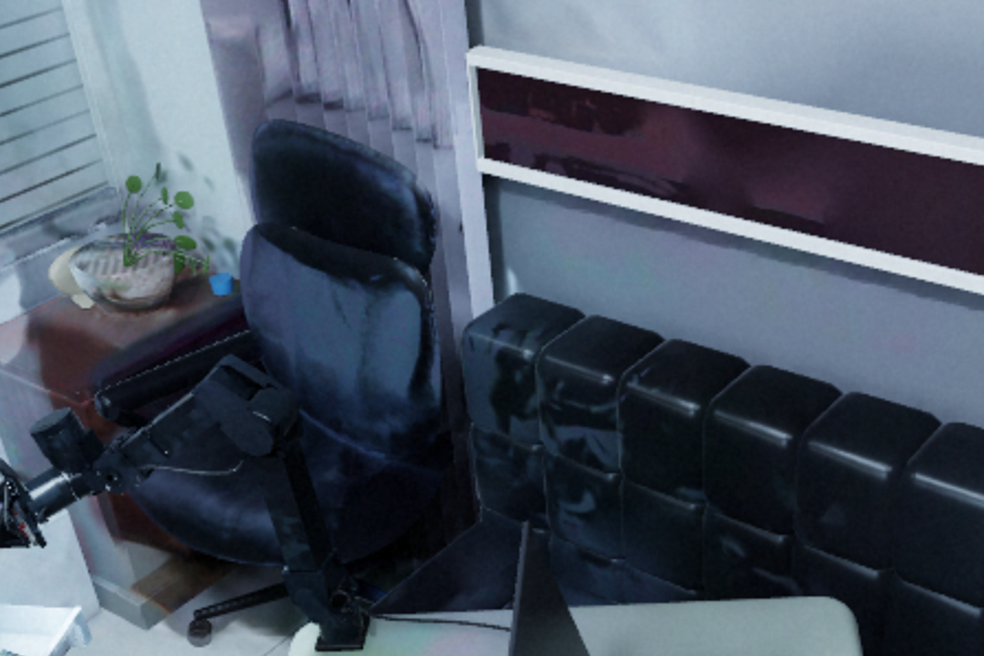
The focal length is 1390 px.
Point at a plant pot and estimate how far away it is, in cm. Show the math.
Location: (141, 287)
Edge pixels: (92, 299), (184, 225)
Apparent span = sqrt((184 - 92)**2 + (299 - 225)**2) = 118 px
Real span ~ 26.9 cm
Depth = focal length * real span / apparent span = 1390 * 26.9 / 118 = 316.9 cm
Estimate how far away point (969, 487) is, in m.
1.987
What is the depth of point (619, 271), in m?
2.528
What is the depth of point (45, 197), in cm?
313.0
